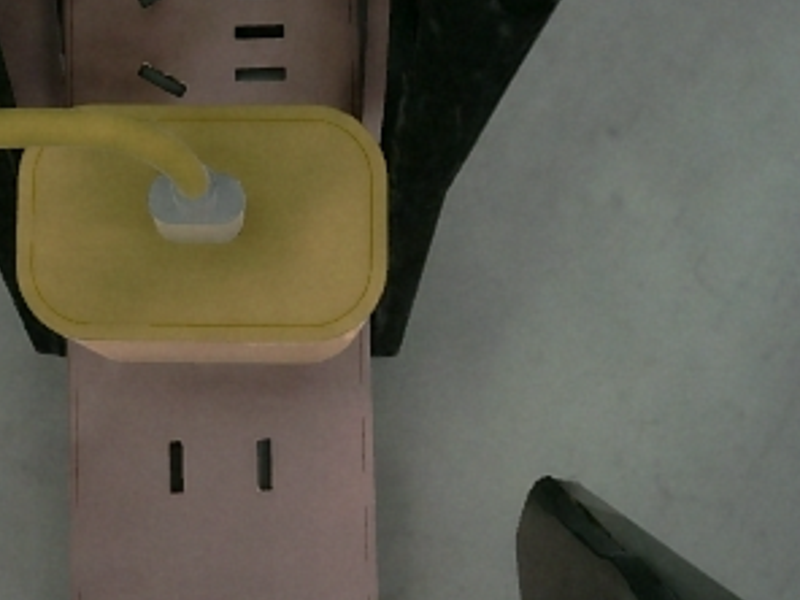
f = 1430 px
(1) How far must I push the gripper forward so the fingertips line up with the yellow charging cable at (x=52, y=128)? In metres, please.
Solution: roughly 0.008 m
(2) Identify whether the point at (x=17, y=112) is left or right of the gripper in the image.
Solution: left
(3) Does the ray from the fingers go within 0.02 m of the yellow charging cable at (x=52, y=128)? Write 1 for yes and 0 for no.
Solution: 0
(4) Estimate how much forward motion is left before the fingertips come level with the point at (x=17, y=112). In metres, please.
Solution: roughly 0.009 m
